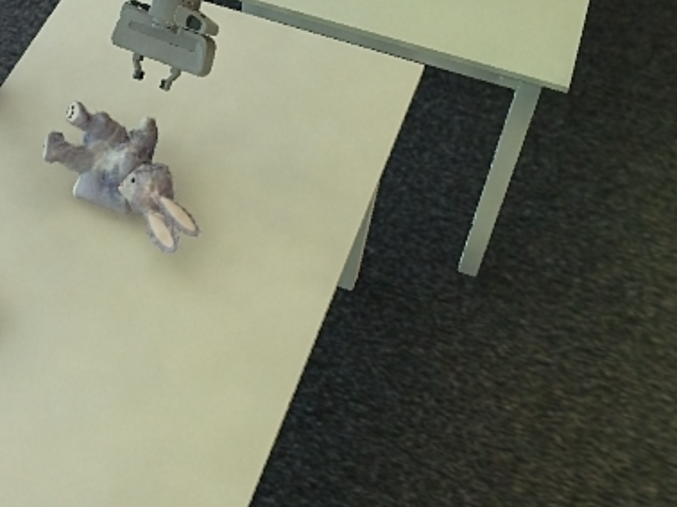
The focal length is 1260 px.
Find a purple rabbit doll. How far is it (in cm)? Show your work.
Position in the image: (110, 163)
Edges: (108, 209), (159, 132)
Span in pixels = √((159 - 108)² + (209 - 132)²) = 92 px
True span ≈ 18.0 cm
Depth = focal length · true span / span in pixels = 1260 · 18.0 / 92 = 246.5 cm
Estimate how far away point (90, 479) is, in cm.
207.0
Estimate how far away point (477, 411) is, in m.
3.040
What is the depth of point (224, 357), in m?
2.223
